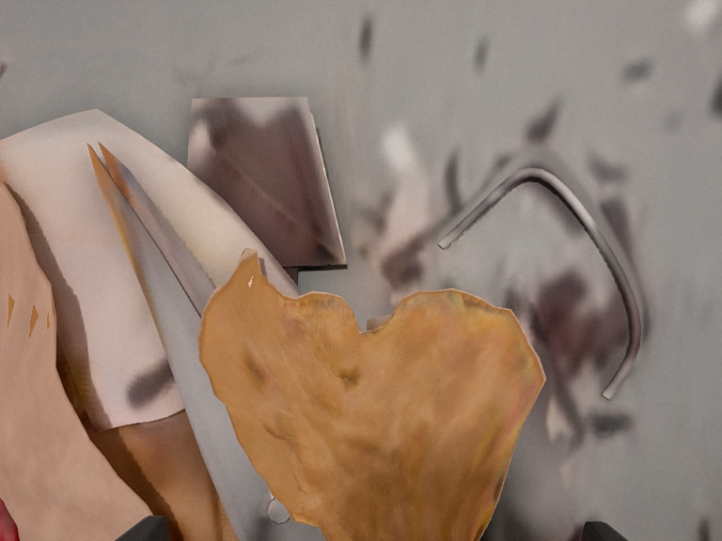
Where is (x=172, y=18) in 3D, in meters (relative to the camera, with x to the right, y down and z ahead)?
(-0.068, -0.090, 0.256)

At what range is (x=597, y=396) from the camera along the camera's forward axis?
8.44 inches

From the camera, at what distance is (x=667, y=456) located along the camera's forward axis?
0.209m

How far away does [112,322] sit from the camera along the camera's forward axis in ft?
0.702

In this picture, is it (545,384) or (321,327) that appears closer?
(321,327)

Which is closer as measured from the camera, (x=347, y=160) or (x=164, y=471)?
(x=164, y=471)

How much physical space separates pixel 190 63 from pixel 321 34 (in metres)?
0.047

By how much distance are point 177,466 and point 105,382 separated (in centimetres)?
3.3

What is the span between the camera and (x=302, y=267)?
0.757 ft

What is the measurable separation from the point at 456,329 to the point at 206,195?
0.283 ft

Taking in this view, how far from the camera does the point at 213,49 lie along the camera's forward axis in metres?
0.252

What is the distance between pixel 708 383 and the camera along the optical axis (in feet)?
0.698

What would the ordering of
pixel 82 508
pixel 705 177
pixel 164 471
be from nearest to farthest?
pixel 82 508, pixel 164 471, pixel 705 177

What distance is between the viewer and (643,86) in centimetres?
23.6

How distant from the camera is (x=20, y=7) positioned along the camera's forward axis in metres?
0.262

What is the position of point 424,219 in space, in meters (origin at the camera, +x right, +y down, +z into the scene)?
(0.021, -0.017, 0.231)

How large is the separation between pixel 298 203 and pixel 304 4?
3.12 inches
